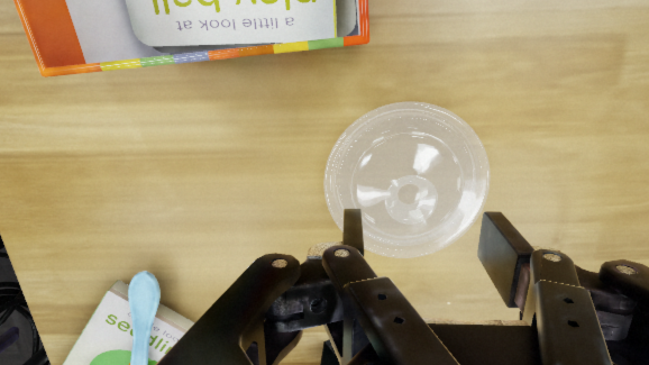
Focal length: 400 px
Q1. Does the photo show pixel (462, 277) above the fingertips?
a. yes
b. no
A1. b

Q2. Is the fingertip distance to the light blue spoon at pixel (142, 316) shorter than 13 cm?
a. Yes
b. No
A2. b

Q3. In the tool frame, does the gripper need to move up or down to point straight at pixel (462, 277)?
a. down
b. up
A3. a

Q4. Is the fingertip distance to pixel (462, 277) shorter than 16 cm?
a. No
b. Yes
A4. b

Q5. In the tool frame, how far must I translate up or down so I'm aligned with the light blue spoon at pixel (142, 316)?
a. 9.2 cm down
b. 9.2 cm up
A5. a

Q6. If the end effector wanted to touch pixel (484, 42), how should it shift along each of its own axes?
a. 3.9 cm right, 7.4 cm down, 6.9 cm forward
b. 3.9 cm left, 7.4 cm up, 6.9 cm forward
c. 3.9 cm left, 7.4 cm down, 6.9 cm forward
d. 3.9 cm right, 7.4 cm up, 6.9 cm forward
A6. d

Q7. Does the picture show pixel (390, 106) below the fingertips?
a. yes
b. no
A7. b

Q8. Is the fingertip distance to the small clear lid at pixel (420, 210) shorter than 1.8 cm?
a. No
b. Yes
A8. a

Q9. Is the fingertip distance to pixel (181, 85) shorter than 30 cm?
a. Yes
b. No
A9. a

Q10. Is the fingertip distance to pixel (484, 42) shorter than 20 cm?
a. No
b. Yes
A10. b

